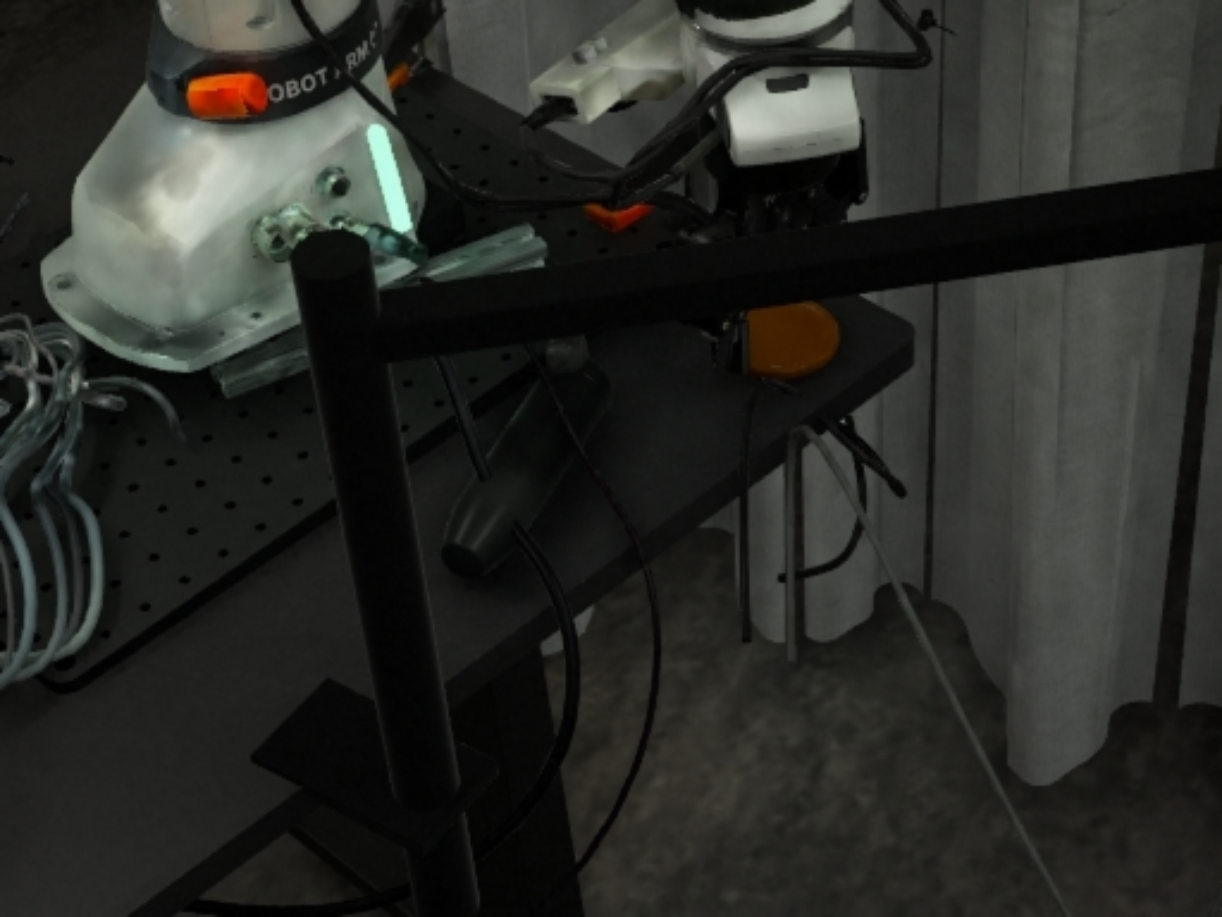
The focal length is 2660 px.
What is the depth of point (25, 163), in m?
1.67
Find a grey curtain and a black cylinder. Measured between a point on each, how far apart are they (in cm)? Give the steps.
Grey curtain: pixel (1048, 426), depth ≈ 202.9 cm
Black cylinder: pixel (519, 471), depth ≈ 136.7 cm
Offset across the image ≈ 38.3 cm
Depth offset = 202.9 - 136.7 = 66.2 cm
Straight-line distance = √(offset across the image² + depth offset²) = √(38.3² + 66.2²) = 76.5 cm
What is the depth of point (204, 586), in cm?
135.8
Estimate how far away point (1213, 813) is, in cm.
229.1
